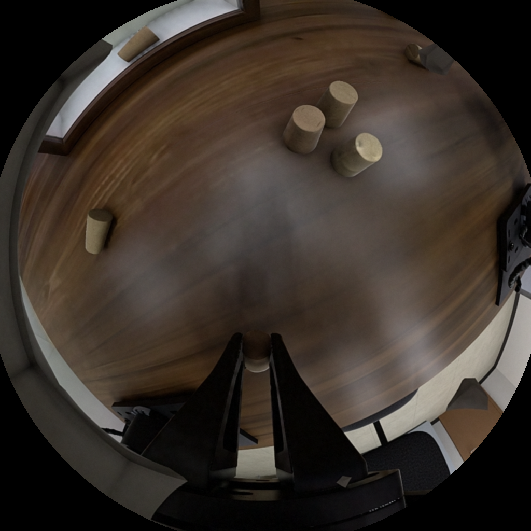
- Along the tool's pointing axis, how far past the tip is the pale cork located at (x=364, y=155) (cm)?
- 2.7 cm
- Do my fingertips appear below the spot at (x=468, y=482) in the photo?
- no
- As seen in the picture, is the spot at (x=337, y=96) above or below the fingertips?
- above
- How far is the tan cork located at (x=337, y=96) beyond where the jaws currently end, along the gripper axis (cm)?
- 3.8 cm
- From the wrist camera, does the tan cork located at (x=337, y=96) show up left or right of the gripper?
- right
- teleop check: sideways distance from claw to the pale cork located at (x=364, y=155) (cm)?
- right by 5.1 cm
